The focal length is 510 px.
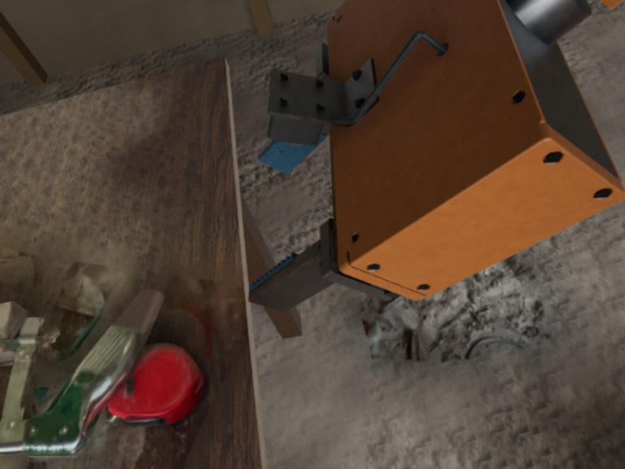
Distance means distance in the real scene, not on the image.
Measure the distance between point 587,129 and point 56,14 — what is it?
2147mm

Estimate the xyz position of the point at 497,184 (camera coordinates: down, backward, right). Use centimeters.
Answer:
(-1.5, -14.9, 5.4)

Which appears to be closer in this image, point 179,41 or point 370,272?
point 370,272

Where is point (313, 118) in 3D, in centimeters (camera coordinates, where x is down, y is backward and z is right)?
(-4.9, -21.4, 0.1)

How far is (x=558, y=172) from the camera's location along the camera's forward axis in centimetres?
14.5

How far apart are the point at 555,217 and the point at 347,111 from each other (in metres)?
0.098

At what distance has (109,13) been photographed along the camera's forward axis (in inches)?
74.55

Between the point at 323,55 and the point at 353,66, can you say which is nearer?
the point at 353,66

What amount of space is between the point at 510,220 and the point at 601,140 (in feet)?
0.134

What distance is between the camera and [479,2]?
175 millimetres

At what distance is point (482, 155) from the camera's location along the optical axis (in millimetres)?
150

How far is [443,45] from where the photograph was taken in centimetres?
18.2

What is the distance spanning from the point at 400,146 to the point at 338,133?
1.88 inches

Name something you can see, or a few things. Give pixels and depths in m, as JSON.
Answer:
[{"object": "hacksaw", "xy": [137, 317], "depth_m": 0.441}, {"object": "red tape measure", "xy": [163, 398], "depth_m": 0.407}]

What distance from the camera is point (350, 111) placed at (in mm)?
219

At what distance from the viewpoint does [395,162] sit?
0.184m

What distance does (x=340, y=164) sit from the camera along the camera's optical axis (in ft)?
0.706
